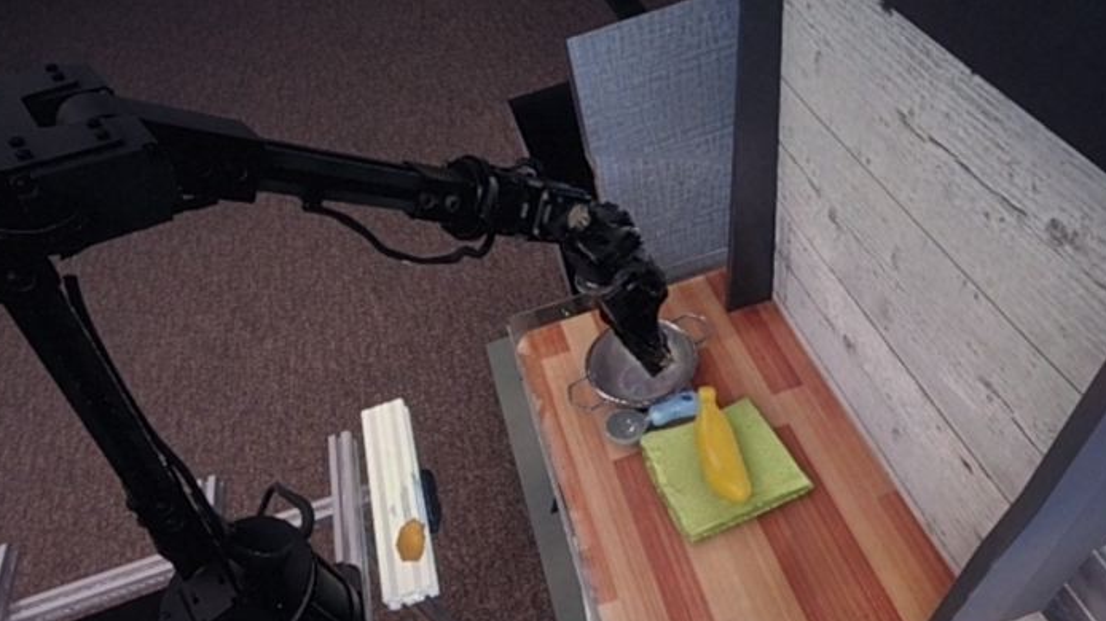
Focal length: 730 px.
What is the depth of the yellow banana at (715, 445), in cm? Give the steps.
Physical size: about 8.9 cm
Edges: (698, 395), (735, 502)
Size in pixels = sqrt((735 - 698)^2 + (502 - 395)^2) = 113 px
Depth = focal length * physical size / size in pixels = 730 * 8.9 / 113 = 57.5 cm
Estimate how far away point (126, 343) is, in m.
1.630
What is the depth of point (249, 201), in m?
0.325
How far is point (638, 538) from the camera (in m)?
0.564
